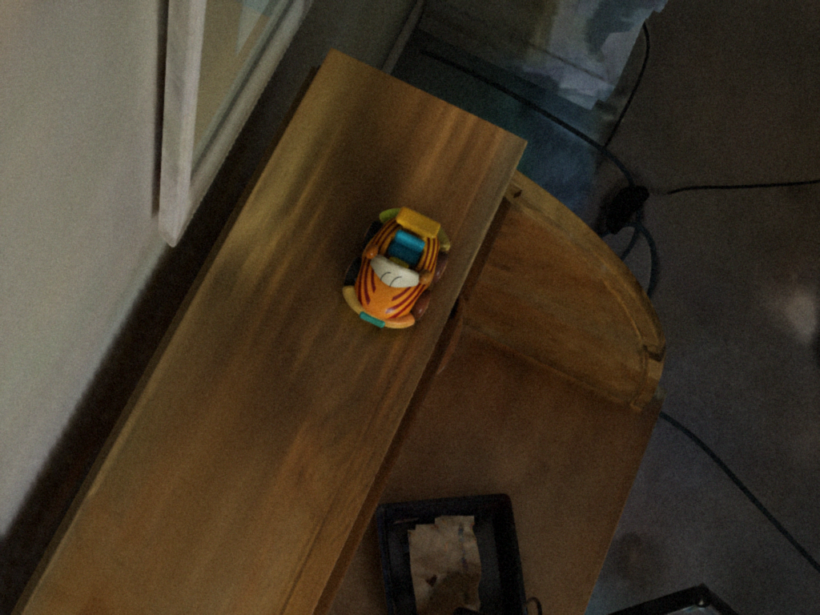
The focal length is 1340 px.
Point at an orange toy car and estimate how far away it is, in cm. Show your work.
Position in the image: (399, 247)
Opposite edges: (370, 322), (423, 215)
Span in the image = sqrt((423 - 370)^2 + (322 - 215)^2) = 119 px
Physical span: about 11.5 cm
Depth = focal length * physical span / span in the image = 1340 * 11.5 / 119 = 129.5 cm
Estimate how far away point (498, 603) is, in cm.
166.5
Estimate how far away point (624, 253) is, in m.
2.726
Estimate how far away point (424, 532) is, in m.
1.661
